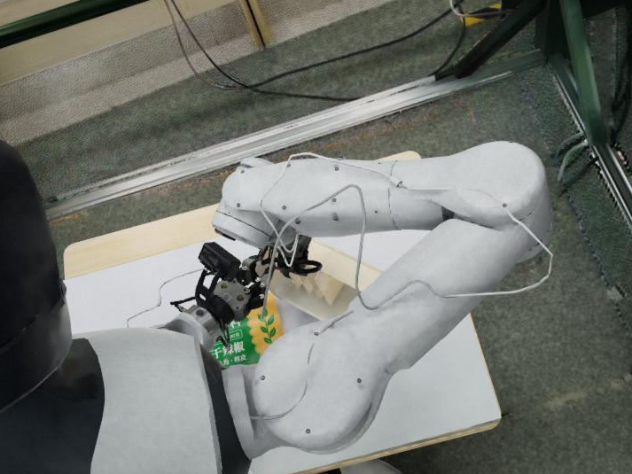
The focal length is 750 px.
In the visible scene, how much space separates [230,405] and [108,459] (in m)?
0.138

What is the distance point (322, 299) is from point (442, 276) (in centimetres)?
64.9

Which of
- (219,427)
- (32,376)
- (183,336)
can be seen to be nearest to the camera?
(32,376)

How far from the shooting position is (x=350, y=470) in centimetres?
160.7

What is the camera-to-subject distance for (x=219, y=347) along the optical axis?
141.4cm

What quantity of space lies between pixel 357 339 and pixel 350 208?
18.0cm

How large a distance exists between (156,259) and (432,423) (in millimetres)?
655

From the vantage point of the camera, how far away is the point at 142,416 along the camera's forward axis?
0.652 meters

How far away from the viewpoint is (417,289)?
0.742 m

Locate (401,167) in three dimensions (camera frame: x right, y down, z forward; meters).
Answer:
(0.097, -0.079, 0.845)

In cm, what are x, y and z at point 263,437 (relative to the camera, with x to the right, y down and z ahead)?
(-5.2, 19.7, 73.4)

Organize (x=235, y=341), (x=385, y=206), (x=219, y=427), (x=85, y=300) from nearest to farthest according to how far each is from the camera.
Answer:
(x=219, y=427) < (x=385, y=206) < (x=235, y=341) < (x=85, y=300)

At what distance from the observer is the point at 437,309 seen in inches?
29.20

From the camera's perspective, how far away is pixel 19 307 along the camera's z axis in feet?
1.748

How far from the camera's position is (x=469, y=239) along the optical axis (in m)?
0.756

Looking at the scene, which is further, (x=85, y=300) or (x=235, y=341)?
(x=85, y=300)

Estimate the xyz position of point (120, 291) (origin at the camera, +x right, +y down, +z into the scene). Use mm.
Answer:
(-404, 112, 1534)

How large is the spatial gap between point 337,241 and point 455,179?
70.9cm

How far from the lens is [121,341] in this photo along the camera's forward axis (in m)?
0.746

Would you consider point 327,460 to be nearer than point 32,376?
No

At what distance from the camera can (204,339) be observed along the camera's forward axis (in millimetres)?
1221

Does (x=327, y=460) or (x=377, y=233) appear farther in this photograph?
(x=377, y=233)

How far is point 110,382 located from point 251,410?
142mm
